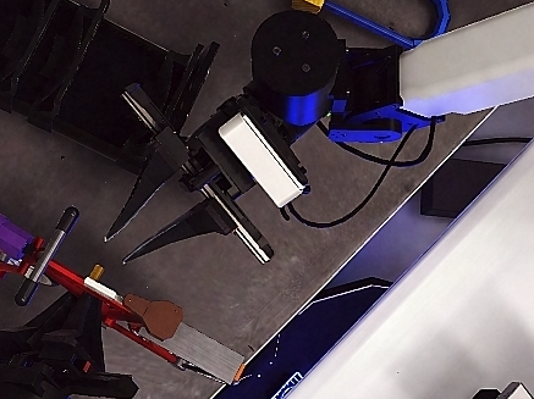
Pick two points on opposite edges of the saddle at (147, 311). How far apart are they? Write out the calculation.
Physical size ~ 4.1 cm
Endpoints: (123, 300), (177, 326)
Size in the image = sqrt((177 - 123)**2 + (326 - 300)**2) = 60 px
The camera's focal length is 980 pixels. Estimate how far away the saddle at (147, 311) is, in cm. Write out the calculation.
Depth = focal length * physical size / size in the image = 980 * 4.1 / 60 = 67.0 cm
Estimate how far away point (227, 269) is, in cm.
90.6
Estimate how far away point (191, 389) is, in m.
0.892
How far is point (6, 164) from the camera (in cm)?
87.0
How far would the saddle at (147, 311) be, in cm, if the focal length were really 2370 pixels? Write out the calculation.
Depth = focal length * physical size / size in the image = 2370 * 4.1 / 60 = 161.9 cm
